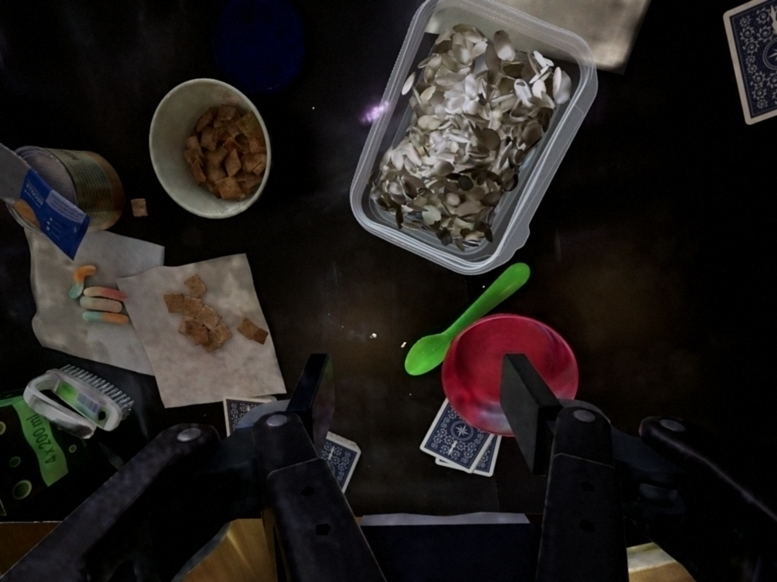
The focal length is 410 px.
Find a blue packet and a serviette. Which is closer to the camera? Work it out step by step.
Blue packet: at (48, 213), depth ≈ 38.9 cm
Serviette: at (184, 372), depth ≈ 48.9 cm
Depths: 38.9 < 48.9
Closer: blue packet
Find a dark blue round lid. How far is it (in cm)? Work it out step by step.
Location: (254, 32)
Edge pixels: (212, 47), (307, 47)
Apparent span = 307 - 212 = 95 px
Real span ≈ 9.1 cm
Depth = focal length · real span / apparent span = 410 · 9.1 / 95 = 39.3 cm
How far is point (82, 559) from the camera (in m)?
0.063
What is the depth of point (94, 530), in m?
0.068
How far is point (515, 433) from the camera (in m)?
0.129
